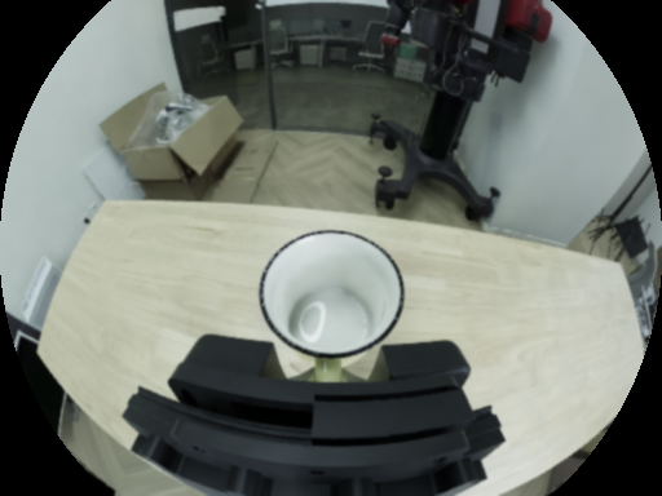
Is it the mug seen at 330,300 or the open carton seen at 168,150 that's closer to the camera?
mug

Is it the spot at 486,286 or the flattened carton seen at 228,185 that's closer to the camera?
spot at 486,286

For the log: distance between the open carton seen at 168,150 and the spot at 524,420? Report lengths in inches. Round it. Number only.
66

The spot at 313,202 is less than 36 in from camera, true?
no

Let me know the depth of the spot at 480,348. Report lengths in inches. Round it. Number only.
11

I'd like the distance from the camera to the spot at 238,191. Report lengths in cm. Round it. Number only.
143

